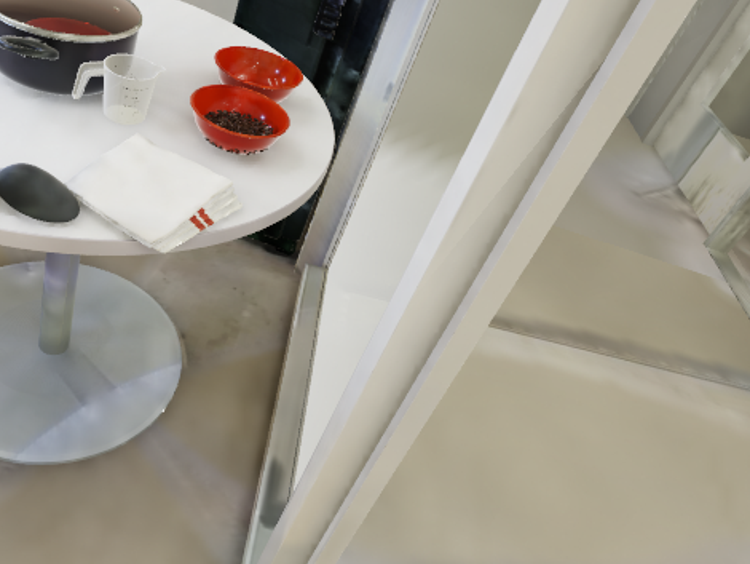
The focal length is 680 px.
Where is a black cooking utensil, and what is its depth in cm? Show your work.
Position in the image: (43, 187)
Edge pixels: (13, 209), (35, 165)
Size in pixels = sqrt((35 - 13)^2 + (209 - 165)^2) = 49 px
Real size: about 6.1 cm
Distance = focal length * real size / size in pixels = 680 * 6.1 / 49 = 84.7 cm
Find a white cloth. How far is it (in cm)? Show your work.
Position in the image: (189, 194)
Edge pixels: (90, 162), (211, 224)
Size in pixels = sqrt((211 - 90)^2 + (224 - 162)^2) = 136 px
Real size: about 18.2 cm
Distance = focal length * real size / size in pixels = 680 * 18.2 / 136 = 91.0 cm
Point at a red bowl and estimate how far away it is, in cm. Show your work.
Position in the image: (273, 117)
Edge pixels: (189, 103), (280, 134)
Size in pixels = sqrt((280 - 189)^2 + (134 - 103)^2) = 96 px
Real size: about 14.8 cm
Distance = focal length * real size / size in pixels = 680 * 14.8 / 96 = 104.8 cm
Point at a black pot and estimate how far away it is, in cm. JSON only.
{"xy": [61, 66], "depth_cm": 101.5}
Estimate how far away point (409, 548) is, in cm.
143.6
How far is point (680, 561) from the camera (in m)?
1.600
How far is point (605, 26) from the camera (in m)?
0.499
